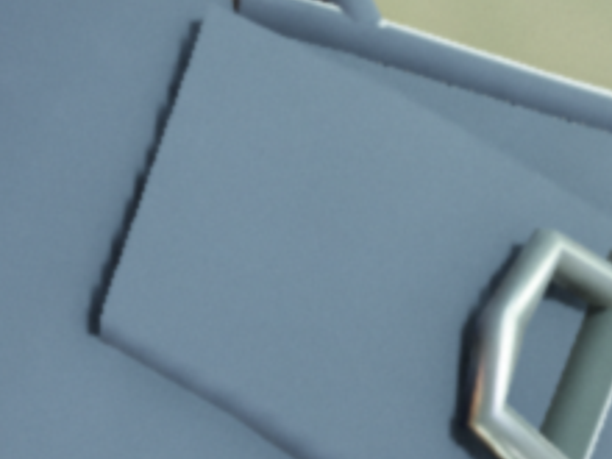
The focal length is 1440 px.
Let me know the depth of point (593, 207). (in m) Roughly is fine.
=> 0.10 m
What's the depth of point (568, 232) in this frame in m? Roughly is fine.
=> 0.09 m
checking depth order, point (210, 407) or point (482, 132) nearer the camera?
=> point (210, 407)
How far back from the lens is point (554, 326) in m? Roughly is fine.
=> 0.09 m
